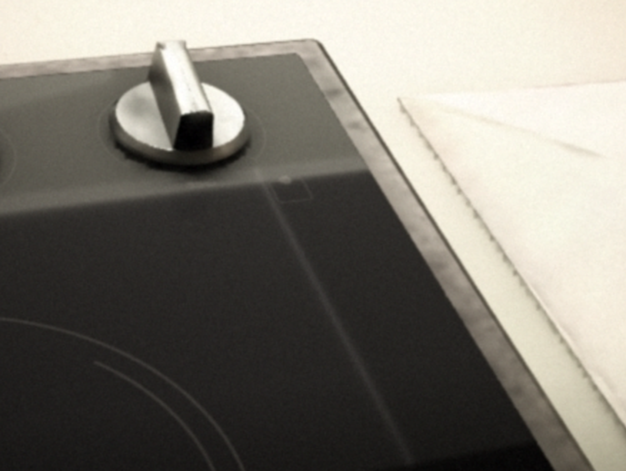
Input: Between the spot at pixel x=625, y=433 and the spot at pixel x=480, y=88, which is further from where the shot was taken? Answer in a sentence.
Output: Of the spot at pixel x=480, y=88 and the spot at pixel x=625, y=433, the more distant from the viewpoint is the spot at pixel x=480, y=88.
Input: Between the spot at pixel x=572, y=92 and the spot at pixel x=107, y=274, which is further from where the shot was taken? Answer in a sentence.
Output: Of the spot at pixel x=107, y=274 and the spot at pixel x=572, y=92, the more distant from the viewpoint is the spot at pixel x=572, y=92.
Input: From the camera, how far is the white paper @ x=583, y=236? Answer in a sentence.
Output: The white paper @ x=583, y=236 sits 47.7 centimetres from the camera.
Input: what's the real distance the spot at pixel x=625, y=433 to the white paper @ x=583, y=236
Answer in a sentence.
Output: The segment joining the spot at pixel x=625, y=433 and the white paper @ x=583, y=236 has a length of 7.3 centimetres.
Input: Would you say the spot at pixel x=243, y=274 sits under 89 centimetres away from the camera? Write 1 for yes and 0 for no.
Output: 1
